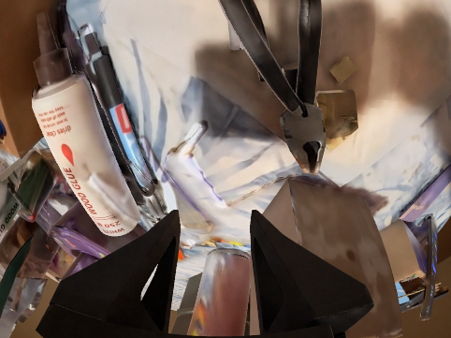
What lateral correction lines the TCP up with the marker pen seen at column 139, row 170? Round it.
8 centimetres left.
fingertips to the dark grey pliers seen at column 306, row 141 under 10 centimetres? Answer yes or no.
Yes.
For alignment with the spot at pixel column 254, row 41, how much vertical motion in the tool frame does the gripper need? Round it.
9 centimetres up.
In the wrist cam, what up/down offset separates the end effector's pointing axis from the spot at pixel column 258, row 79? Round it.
7 centimetres up.
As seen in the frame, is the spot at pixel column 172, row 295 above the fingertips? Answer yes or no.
No.
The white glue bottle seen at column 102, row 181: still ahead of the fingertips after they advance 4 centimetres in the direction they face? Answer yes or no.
Yes.
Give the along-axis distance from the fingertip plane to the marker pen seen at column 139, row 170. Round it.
9 centimetres.
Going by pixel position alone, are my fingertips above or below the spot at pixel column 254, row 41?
Below.
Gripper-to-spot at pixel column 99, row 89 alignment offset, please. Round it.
10 centimetres left / 6 centimetres up.
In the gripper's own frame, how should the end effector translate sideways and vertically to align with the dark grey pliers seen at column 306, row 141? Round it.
6 centimetres right / 3 centimetres up.
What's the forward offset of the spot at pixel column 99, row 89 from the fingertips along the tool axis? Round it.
8 centimetres.
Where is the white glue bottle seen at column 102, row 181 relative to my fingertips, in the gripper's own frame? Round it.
11 centimetres left / 2 centimetres down / 7 centimetres forward.
